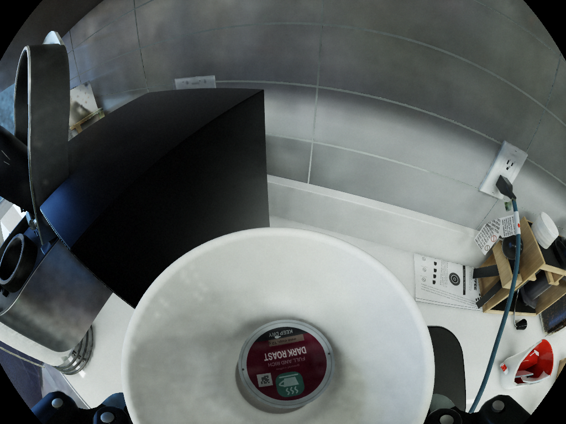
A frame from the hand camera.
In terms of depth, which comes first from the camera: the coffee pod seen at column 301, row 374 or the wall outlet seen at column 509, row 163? coffee pod
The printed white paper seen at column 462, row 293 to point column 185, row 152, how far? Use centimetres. 56.8
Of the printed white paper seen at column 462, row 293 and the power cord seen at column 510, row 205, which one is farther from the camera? printed white paper
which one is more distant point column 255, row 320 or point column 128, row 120 point column 128, row 120
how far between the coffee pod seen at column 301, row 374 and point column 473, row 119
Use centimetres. 40.2
